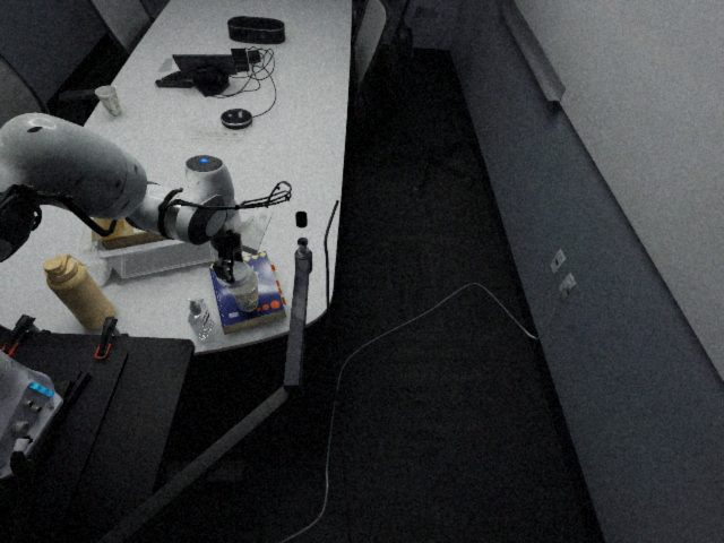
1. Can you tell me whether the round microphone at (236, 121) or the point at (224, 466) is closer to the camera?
the point at (224, 466)
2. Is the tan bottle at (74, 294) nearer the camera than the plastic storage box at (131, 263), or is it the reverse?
the tan bottle
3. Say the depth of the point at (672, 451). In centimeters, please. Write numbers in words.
one hundred twenty-one centimetres
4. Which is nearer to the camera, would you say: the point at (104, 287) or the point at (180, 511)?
the point at (104, 287)
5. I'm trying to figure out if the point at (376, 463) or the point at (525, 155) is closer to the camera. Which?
the point at (376, 463)
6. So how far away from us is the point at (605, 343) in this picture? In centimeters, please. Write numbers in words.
one hundred fifty-two centimetres
